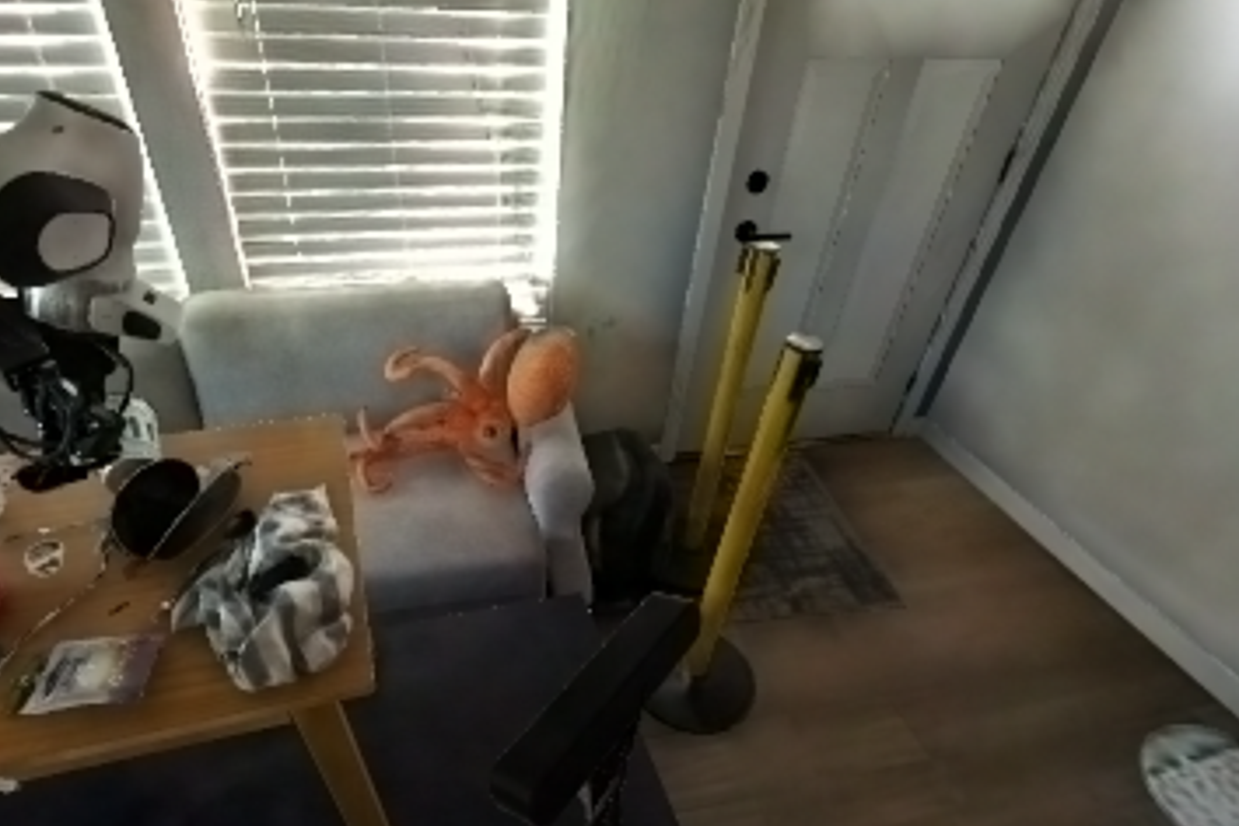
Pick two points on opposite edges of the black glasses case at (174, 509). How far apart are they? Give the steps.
Physical size: about 13.9 cm
Endpoints: (109, 509), (230, 509)
Size in pixels = 230 - 109 = 121 px
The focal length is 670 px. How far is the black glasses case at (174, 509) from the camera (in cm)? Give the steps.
Distance from the camera = focal length * physical size / size in pixels = 670 * 13.9 / 121 = 77.0 cm
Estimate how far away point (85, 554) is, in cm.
78.5
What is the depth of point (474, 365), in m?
1.913
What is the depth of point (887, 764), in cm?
160.3
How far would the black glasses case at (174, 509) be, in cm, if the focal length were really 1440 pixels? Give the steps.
Distance from the camera = focal length * physical size / size in pixels = 1440 * 13.9 / 121 = 165.4 cm
